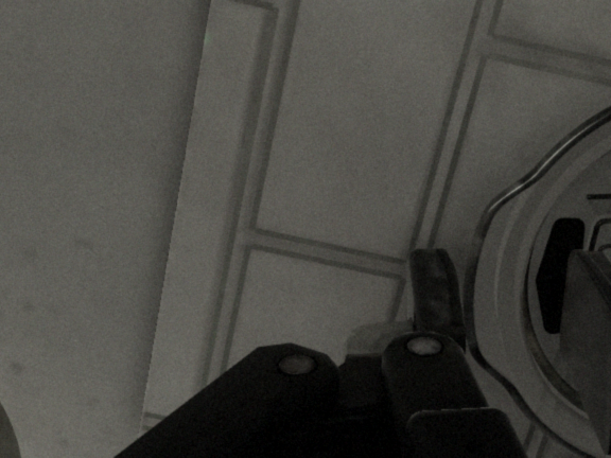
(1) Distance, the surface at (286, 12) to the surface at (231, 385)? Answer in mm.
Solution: My estimate is 80 millimeters.
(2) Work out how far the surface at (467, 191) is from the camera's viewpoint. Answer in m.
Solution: The camera is 0.178 meters from the surface at (467, 191).
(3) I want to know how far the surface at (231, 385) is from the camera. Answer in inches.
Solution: Estimated at 4.6 inches.
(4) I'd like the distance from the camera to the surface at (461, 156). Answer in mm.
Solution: It's roughly 175 millimeters from the lens.
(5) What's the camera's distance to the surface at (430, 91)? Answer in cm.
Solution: It's roughly 17.1 centimeters from the lens.
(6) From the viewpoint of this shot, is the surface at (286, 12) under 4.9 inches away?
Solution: Nope
